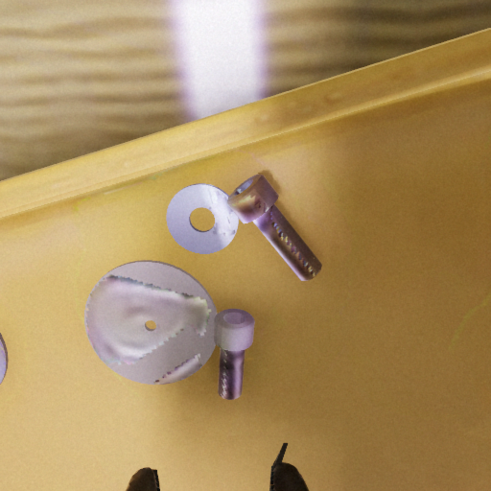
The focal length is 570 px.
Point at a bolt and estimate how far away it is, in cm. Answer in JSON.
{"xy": [239, 338], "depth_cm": 13.2}
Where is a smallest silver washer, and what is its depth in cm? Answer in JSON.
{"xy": [204, 244], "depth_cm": 13.3}
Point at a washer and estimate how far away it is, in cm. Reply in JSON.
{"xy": [129, 301], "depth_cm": 14.0}
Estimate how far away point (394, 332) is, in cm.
13.8
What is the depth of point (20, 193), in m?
0.071
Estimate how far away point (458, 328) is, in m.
0.136
